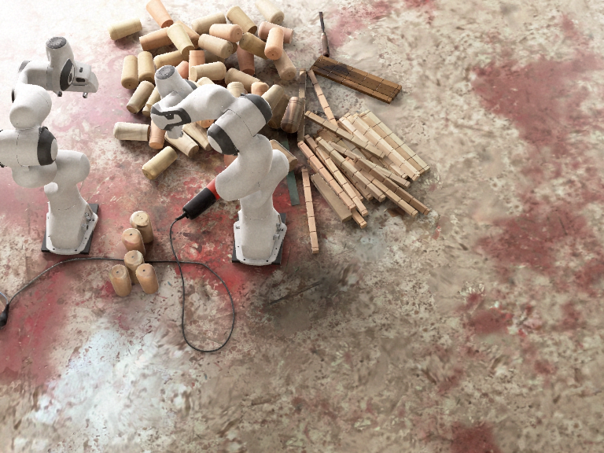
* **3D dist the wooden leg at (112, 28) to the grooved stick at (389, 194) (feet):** 4.3
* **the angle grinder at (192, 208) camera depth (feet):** 14.5
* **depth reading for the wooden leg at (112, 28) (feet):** 15.9
